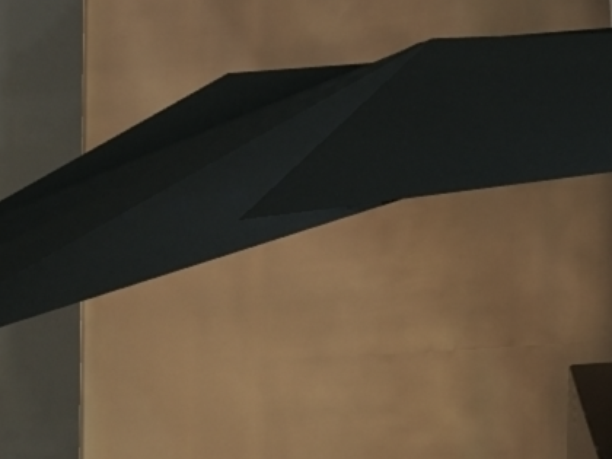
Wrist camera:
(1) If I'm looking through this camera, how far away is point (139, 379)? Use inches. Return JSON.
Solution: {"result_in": 8.6}
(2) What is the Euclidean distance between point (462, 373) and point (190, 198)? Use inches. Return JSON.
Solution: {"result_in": 5.6}
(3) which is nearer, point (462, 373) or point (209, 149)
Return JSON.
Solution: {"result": "point (209, 149)"}
